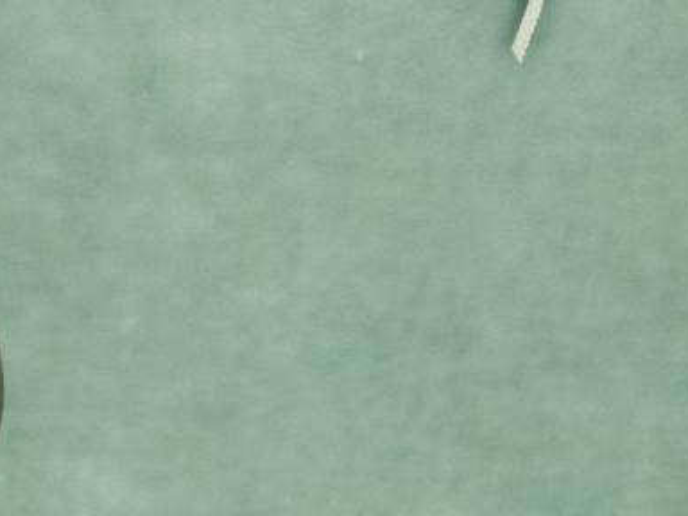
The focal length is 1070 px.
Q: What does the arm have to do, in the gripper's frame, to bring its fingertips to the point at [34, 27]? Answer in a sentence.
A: In the gripper frame, the offset from the fingertips to the point at [34, 27] is 11.0 cm to the left, 4.9 cm down and 29.9 cm forward.
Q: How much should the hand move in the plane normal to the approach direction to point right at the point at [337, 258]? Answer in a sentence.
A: You'd move 0.6 cm to the right and 14.7 cm down.
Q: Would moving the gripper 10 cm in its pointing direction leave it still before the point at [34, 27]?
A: yes
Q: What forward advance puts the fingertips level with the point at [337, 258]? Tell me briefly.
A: Looks like 29.9 cm.
